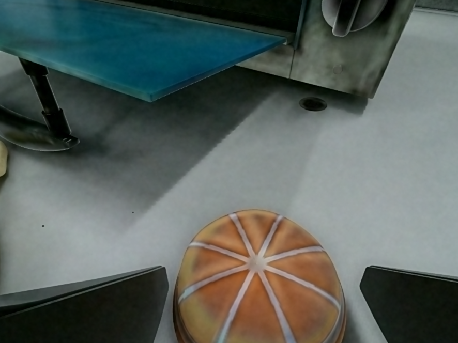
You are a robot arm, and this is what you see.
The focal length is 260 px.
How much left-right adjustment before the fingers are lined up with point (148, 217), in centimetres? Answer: left by 5.7 centimetres
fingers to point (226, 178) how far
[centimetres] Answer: 7.3 centimetres
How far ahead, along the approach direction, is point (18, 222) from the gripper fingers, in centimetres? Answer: 3.9 centimetres
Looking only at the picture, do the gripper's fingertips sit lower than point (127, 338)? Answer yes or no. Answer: no
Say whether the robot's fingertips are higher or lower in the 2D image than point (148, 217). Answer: lower
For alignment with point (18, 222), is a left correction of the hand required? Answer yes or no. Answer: yes
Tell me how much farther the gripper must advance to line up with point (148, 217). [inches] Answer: 1.7 inches
